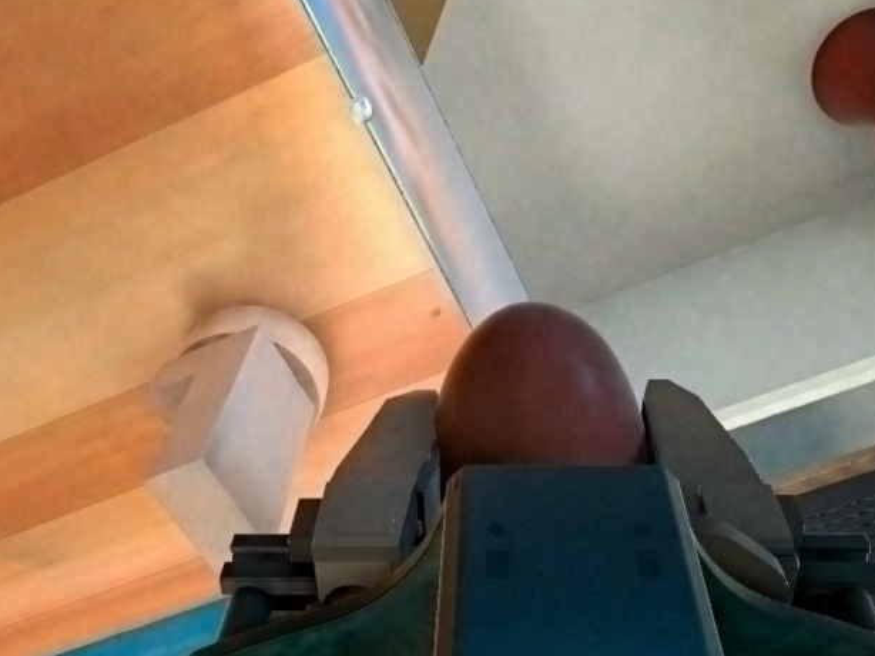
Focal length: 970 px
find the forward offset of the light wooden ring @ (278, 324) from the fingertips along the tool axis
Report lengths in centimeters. Around 6.5 centimeters forward.
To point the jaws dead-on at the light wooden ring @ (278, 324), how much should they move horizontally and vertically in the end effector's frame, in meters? Move the gripper 0.065 meters to the left and 0.016 meters down.
